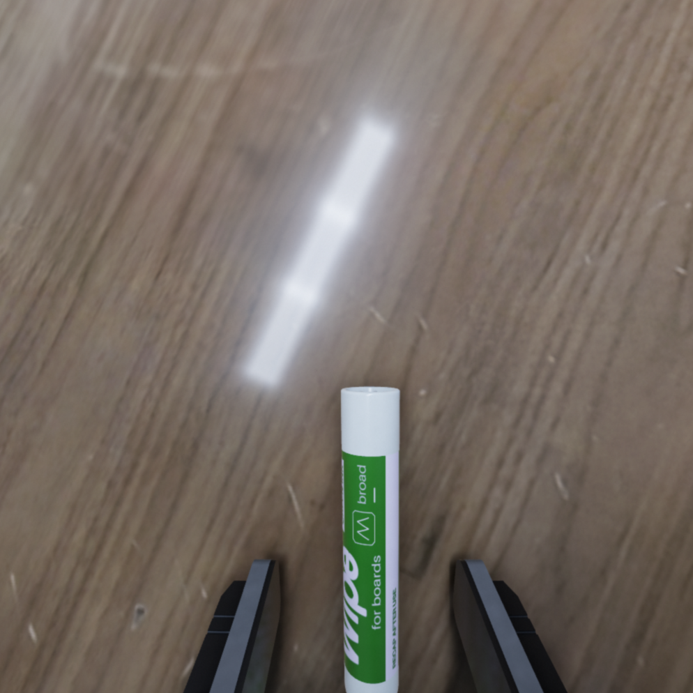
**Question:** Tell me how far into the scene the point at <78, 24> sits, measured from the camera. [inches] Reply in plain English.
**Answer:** The point at <78, 24> sits about 5 inches away.

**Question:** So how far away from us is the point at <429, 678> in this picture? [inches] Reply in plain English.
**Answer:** The depth is 5 inches.

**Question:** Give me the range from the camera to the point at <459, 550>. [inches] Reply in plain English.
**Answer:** Its depth is about 5 inches.

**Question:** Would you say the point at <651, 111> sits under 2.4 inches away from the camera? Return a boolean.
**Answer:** False

